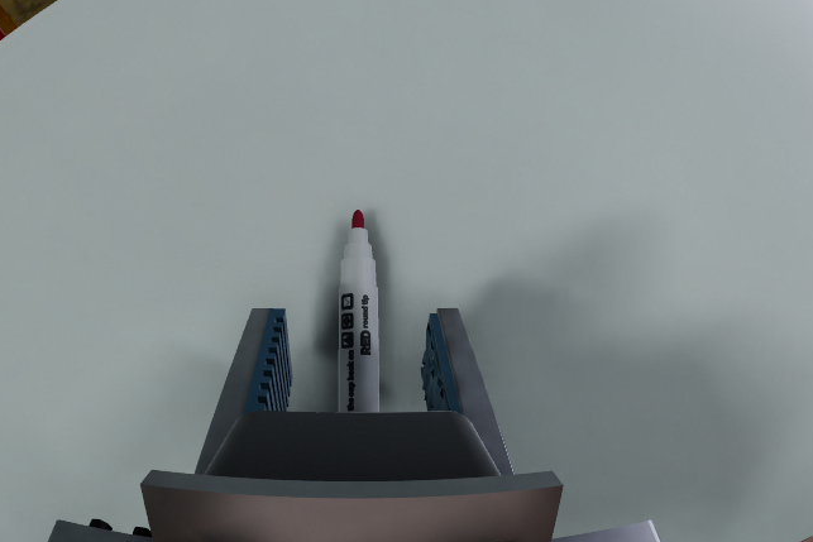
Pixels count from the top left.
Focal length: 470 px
Input: State the lateral offset of the white marker at pixel (362, 305) with respect to the gripper tips.
Output: 0.2 centimeters to the right
Input: Estimate the left/right move needed to align the gripper with the surface at (807, 185).
[1] 24.7 centimeters to the left [2] 24.7 centimeters to the right
Output: [2]
Input: How much further along its pointing direction must the tool tip go to reach the level of the white marker at pixel (362, 305)?
Output: 1.9 centimeters
